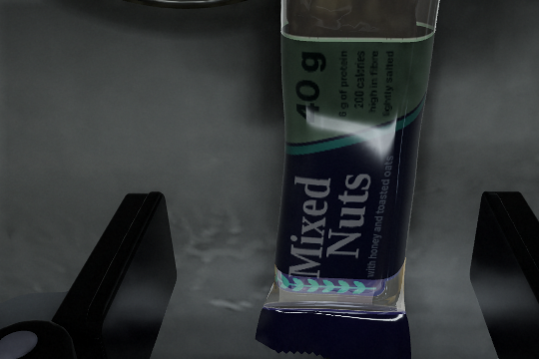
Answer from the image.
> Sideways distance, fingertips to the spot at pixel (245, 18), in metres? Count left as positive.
+0.019
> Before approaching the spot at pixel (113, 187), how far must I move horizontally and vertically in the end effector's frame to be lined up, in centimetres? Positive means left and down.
(+5.8, +1.3)
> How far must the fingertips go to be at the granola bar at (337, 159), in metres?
0.019
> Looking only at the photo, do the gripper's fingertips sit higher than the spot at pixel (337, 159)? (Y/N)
N.
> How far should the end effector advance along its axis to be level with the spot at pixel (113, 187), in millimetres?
38
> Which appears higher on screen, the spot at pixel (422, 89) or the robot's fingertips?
The spot at pixel (422, 89).
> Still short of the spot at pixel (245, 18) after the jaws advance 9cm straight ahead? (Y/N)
N.
